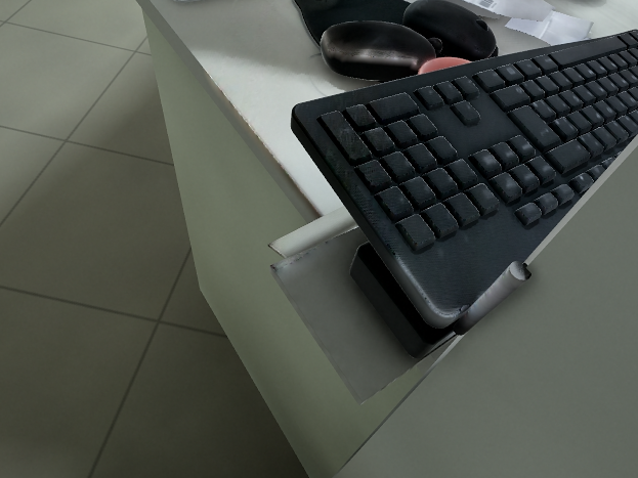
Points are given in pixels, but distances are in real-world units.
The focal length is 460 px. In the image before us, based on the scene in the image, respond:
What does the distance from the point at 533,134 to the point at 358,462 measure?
0.381m

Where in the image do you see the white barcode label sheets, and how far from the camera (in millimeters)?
[509, 1], 488 millimeters

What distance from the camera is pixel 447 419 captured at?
11.34 inches

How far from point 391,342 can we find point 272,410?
0.749 metres

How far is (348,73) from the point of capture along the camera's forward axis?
409mm

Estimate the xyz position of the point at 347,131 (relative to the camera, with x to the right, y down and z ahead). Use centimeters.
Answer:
(1.6, -6.0, 25.3)

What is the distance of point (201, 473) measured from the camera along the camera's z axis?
0.897 meters

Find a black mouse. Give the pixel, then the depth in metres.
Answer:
(385,56), 0.393 metres

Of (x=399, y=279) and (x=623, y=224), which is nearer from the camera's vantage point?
(x=623, y=224)

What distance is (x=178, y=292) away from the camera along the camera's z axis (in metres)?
1.097

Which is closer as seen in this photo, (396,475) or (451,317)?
(451,317)

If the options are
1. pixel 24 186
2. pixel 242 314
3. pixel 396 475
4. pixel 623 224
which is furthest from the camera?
pixel 24 186

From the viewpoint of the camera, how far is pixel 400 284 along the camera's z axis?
0.751ft

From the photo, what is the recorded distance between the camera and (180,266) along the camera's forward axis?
1135 millimetres

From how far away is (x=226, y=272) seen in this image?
2.486 feet

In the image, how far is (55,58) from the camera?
1.506 metres

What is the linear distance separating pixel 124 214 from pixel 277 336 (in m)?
0.733

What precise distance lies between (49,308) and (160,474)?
438 millimetres

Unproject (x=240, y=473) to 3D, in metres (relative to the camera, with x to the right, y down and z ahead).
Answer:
(-0.149, 0.444, 0.904)
